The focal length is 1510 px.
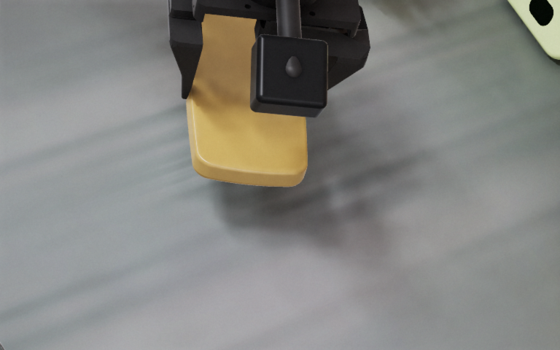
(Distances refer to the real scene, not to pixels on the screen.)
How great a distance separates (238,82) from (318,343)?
183mm

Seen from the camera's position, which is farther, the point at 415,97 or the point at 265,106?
the point at 415,97

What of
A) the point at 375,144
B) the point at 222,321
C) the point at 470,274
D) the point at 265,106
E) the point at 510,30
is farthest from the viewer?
the point at 510,30

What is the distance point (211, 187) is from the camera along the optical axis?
1.01 meters

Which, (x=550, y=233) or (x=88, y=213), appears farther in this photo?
(x=550, y=233)

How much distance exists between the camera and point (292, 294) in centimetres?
96.1

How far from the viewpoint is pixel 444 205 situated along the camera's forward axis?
1.04 meters

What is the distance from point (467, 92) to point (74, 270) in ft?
1.15

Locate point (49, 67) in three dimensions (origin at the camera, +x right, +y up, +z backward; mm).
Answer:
(-162, 75, -1060)

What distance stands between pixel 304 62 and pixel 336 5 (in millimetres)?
77

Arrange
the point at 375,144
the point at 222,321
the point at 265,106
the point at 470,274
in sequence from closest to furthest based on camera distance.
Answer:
the point at 265,106, the point at 222,321, the point at 470,274, the point at 375,144

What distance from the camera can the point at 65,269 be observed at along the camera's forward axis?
93.8 cm

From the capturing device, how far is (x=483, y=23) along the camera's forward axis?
1.19 metres

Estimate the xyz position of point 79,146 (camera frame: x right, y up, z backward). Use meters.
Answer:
(-0.134, 0.019, -1.013)

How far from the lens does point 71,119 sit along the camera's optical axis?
1.03 m

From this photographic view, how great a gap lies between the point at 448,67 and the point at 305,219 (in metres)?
0.21

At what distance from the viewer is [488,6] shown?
47.64 inches

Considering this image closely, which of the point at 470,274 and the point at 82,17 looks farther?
the point at 82,17

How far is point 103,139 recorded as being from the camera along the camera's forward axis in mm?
1022

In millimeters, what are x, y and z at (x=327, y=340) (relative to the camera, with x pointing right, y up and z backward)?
(30, -103, -941)

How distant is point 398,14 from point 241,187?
24.2cm

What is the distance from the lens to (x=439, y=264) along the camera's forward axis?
1.00 metres

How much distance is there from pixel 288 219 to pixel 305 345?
0.10 m
